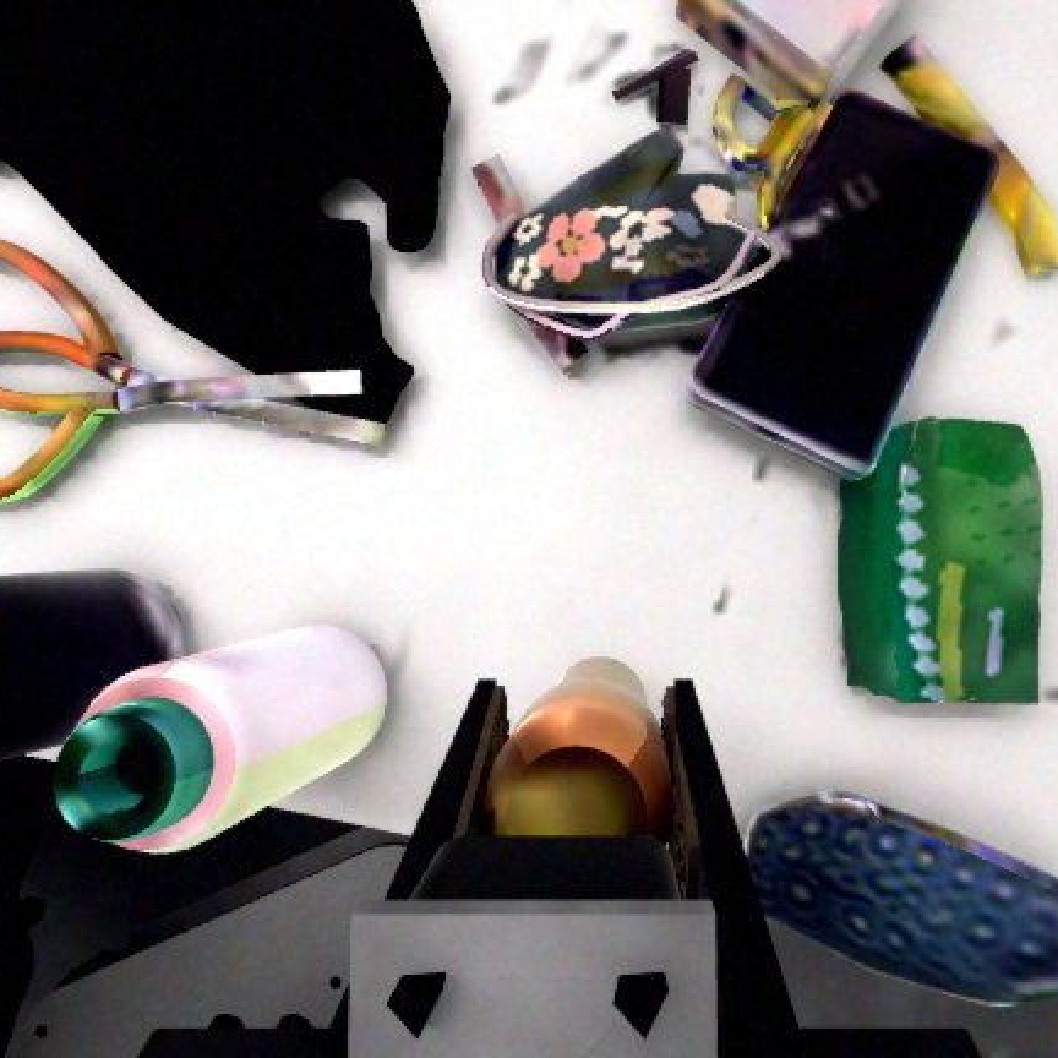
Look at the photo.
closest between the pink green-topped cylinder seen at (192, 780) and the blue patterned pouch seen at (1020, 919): pink green-topped cylinder
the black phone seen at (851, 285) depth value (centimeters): 26
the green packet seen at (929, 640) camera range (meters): 0.24
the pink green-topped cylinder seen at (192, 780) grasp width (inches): 2
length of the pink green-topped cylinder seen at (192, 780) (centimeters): 11
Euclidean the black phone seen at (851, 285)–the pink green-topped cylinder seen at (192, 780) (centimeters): 27
